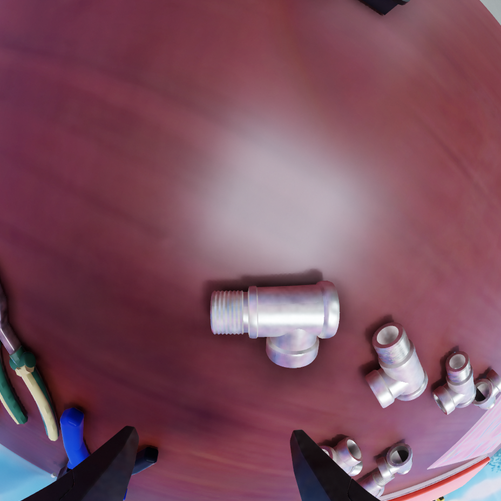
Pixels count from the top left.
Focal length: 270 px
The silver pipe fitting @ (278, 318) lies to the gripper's right.
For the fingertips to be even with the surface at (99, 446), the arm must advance five centimetres.
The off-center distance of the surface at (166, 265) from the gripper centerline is two centimetres to the left.
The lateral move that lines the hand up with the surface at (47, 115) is eight centimetres to the left.
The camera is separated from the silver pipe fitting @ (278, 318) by eleven centimetres.
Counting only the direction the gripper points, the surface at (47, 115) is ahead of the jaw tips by five centimetres.
